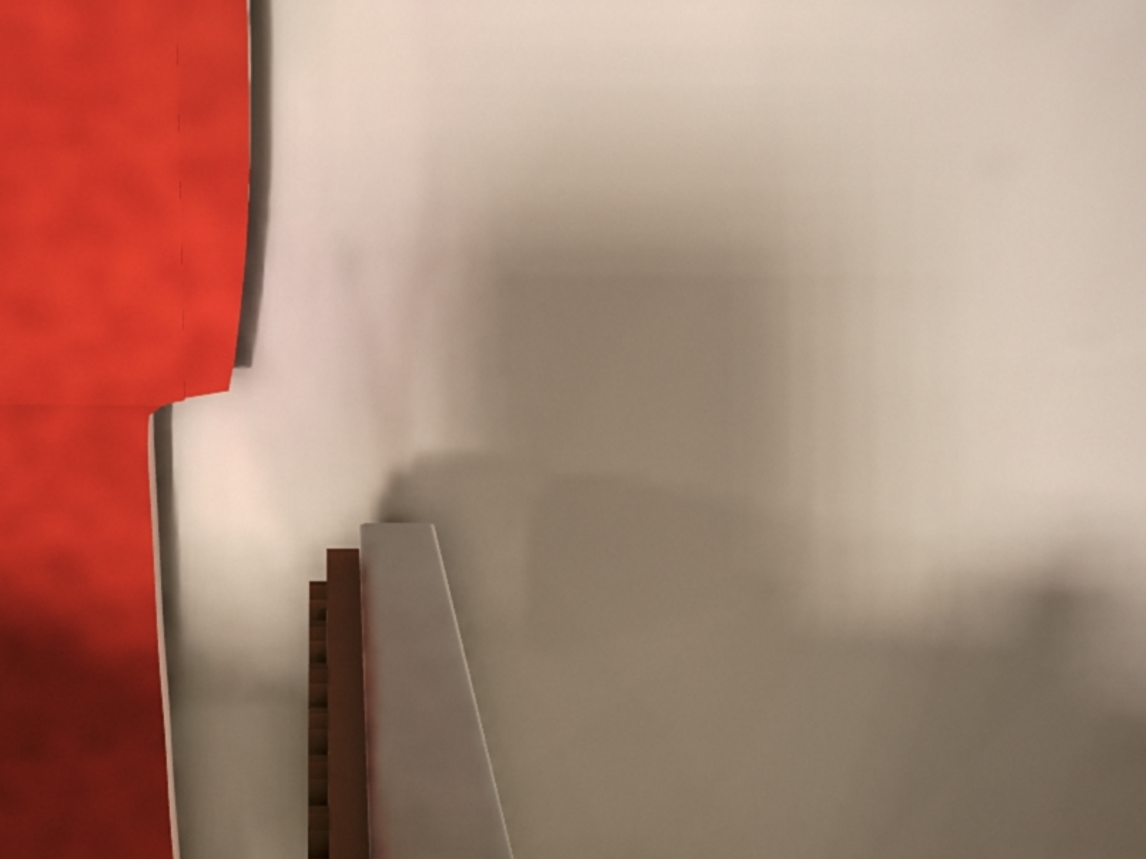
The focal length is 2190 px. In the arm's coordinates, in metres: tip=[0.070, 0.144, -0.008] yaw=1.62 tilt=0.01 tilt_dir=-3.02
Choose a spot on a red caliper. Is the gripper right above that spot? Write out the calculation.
Red caliper: pixel (14, 214)
Spot straight below the gripper: (49, 606)
Offset right in the picture ≈ -0.001 m
Offset up in the picture ≈ 0.028 m
Picture right, in the arm's axes = (cos(yaw), sin(yaw)) = (cos(1.62), sin(1.62)) = (-0.049, 0.999)
Picture up, in the arm's axes = (-sin(yaw), cos(yaw)) = (-0.999, -0.049)
Move = offset right · picture right + offset up · picture up = -0.001 · (-0.049, 0.999) + 0.028 · (-0.999, -0.049) = (-0.028, -0.002) m
New position = tip + move = (0.070, 0.144) + (-0.028, -0.002) = (0.042, 0.142) m
Distance to move = √((-0.028)² + (-0.002)²) = 0.028 m
Lined up (within 0.02 m)? 0.028 ≥ 0.02, so no
